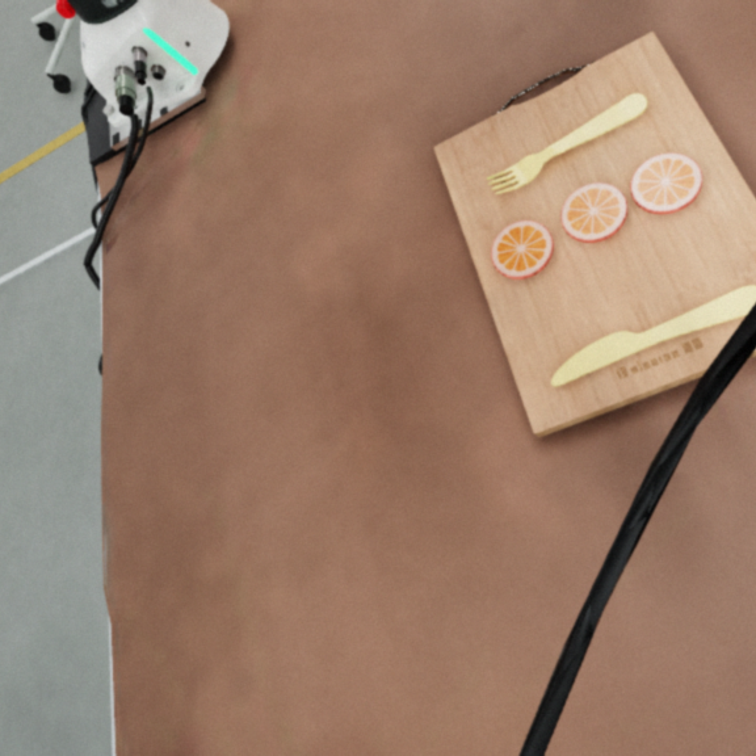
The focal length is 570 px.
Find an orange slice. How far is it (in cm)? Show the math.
Location: (668, 181)
Edges: (631, 183), (701, 183)
Size in pixels = 701 − 631 = 70 px
Physical size ≈ 5.7 cm
Distance = focal length × physical size ÷ size in pixels = 570 × 5.7 ÷ 70 = 46.4 cm
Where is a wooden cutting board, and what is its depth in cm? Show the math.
Location: (731, 248)
Edges: (483, 287), (742, 175)
Size in pixels = √((742 − 483)² + (287 − 175)²) = 282 px
Physical size ≈ 23.5 cm
Distance = focal length × physical size ÷ size in pixels = 570 × 23.5 ÷ 282 = 47.5 cm
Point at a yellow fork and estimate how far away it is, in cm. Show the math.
Location: (612, 121)
Edges: (491, 190), (646, 99)
Size in pixels = √((646 − 491)² + (190 − 99)²) = 180 px
Physical size ≈ 16.0 cm
Distance = focal length × physical size ÷ size in pixels = 570 × 16.0 ÷ 180 = 50.7 cm
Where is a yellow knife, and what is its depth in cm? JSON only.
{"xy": [715, 310], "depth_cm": 45.0}
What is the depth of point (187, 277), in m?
0.70
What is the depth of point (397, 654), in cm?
48.5
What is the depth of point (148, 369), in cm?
68.4
